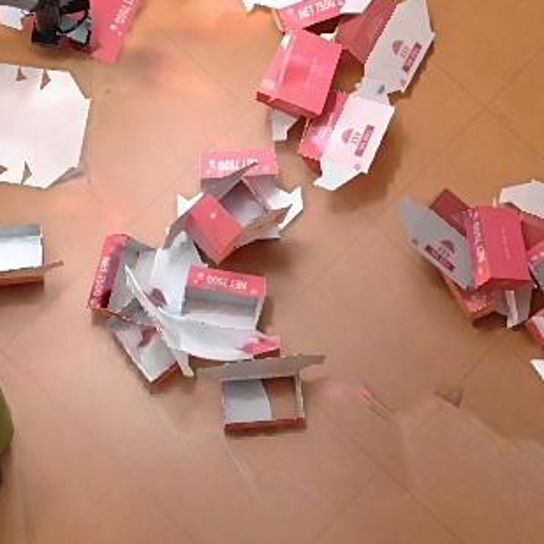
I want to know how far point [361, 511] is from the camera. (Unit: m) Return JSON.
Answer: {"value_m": 3.87}
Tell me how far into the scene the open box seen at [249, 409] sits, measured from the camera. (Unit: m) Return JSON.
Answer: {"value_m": 3.91}
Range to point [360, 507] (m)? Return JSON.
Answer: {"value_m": 3.87}
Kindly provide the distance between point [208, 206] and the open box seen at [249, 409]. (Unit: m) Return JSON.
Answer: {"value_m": 0.48}
